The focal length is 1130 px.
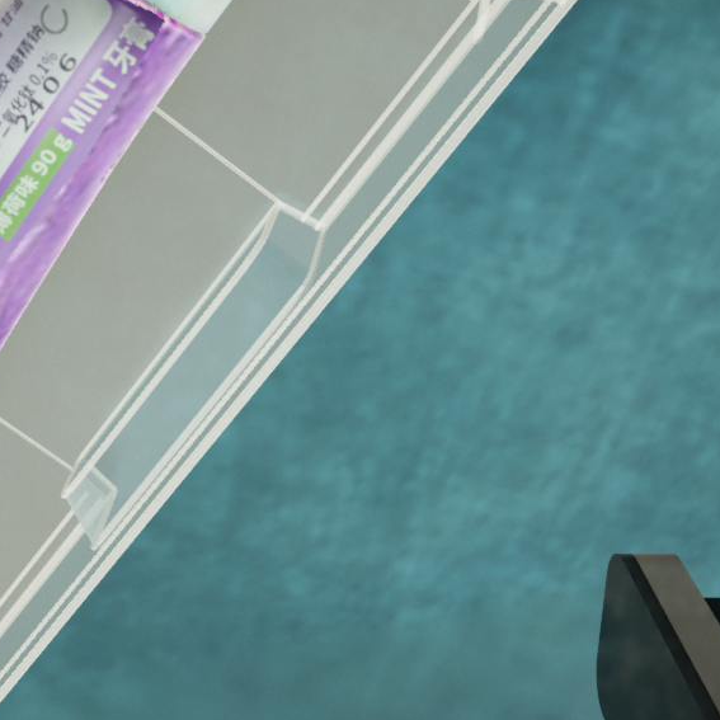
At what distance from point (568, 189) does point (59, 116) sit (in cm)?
10.2

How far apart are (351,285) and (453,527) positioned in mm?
61

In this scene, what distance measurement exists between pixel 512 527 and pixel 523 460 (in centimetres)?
1.7

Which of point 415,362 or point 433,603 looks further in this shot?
point 433,603

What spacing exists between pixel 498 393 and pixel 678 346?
1.50 inches

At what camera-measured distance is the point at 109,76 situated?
184 mm

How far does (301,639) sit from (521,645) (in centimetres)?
5.1

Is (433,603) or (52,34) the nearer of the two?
(52,34)

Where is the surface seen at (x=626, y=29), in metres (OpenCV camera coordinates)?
(0.050, -0.063, 0.218)

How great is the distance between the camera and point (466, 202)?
0.23 metres

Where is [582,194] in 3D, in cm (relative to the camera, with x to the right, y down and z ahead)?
(4.4, -3.3, 23.0)

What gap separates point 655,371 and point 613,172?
4.4cm

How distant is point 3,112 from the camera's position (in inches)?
7.30

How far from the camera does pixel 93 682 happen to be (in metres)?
0.27

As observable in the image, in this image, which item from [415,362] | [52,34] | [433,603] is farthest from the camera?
[433,603]

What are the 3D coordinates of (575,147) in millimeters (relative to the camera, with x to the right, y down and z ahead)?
(42, -42, 226)

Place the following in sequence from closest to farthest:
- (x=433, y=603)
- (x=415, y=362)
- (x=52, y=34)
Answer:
(x=52, y=34) < (x=415, y=362) < (x=433, y=603)

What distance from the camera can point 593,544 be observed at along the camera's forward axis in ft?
0.84

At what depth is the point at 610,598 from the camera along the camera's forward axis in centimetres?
13.7

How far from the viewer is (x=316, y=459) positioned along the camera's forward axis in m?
0.25

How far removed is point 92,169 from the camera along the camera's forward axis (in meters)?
0.20

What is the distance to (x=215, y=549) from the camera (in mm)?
259
